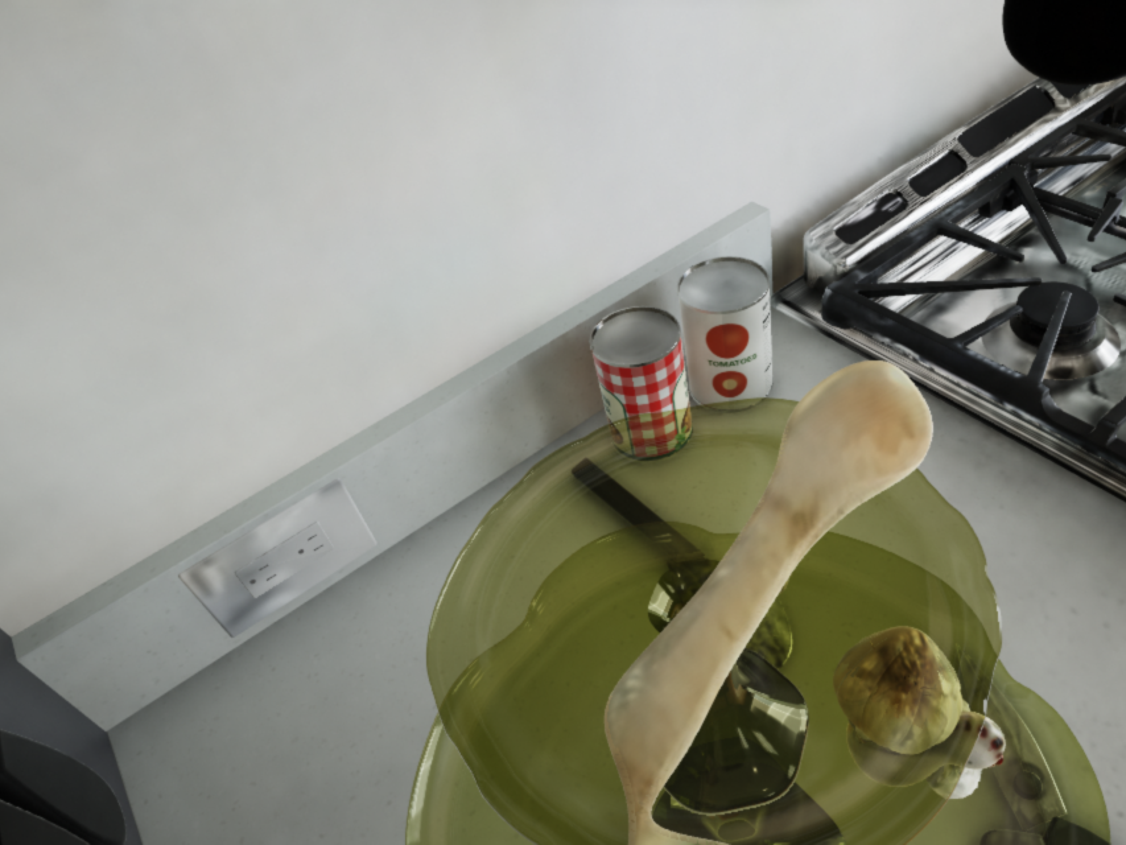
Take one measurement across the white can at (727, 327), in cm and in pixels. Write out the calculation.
True size ≈ 7.2 cm
Edge pixels: (682, 333), (770, 323)
Size in pixels = √((770 - 682)² + (333 - 323)²) = 89 px
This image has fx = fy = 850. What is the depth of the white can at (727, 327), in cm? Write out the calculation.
Depth = focal length · true size / size in pixels = 850 · 7.2 / 89 = 68.8 cm
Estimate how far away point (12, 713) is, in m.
0.492
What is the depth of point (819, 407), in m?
0.394
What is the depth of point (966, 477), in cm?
65.1
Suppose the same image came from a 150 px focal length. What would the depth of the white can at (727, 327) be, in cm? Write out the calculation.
Depth = focal length · true size / size in pixels = 150 · 7.2 / 89 = 12.1 cm
